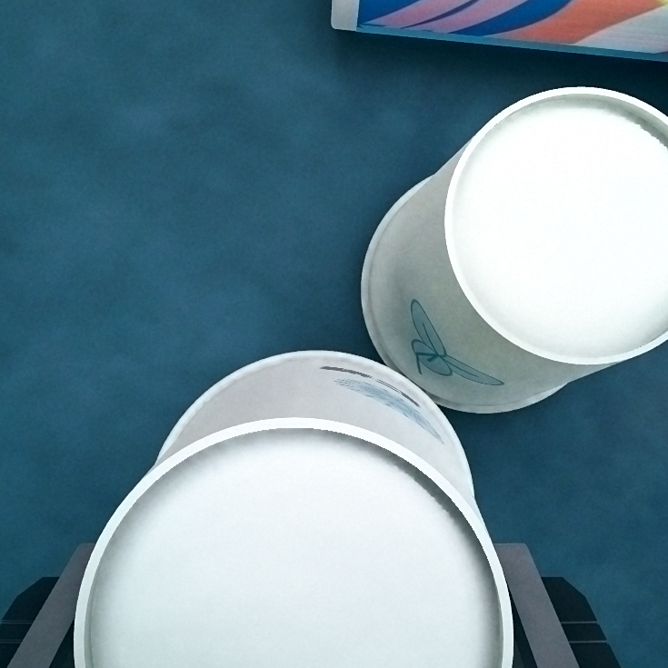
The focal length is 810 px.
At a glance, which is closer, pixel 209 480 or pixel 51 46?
pixel 209 480

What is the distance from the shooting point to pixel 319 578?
10.0 cm

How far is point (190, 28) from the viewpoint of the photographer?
239 mm

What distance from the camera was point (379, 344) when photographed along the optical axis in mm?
230

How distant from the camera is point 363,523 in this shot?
0.100 metres

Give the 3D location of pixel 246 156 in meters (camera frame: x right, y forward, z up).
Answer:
(-0.025, 0.236, 0.052)

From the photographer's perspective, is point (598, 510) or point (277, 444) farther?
point (598, 510)

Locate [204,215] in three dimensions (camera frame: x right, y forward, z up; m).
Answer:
(-0.037, 0.235, 0.034)

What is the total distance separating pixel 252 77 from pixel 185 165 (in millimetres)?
33

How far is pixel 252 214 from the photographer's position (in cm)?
23.5

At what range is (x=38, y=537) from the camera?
0.227 m

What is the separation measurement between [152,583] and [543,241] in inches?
3.73

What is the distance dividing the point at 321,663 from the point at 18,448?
15.6cm

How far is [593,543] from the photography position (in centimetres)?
23.0

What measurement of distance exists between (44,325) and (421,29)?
0.436 feet

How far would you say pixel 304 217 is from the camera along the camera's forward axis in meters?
0.235

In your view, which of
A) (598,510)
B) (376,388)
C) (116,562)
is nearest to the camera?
(116,562)
